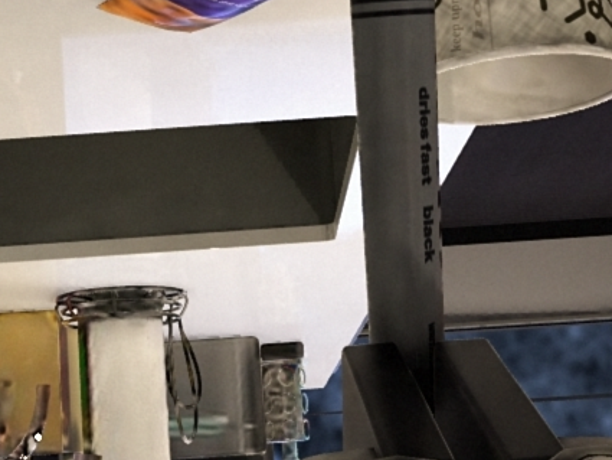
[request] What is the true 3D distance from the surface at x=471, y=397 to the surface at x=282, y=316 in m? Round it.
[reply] About 2.0 m apart.
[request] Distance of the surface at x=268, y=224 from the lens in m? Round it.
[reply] Maybe 1.5 m.
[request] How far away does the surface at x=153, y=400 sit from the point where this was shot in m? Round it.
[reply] Somewhere near 1.7 m.
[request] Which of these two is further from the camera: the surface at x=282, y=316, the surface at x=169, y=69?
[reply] The surface at x=282, y=316 is deeper.
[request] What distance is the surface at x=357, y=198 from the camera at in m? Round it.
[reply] About 1.2 m from the camera.
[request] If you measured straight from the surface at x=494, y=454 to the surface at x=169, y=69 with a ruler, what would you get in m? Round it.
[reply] Roughly 0.7 m in a straight line.
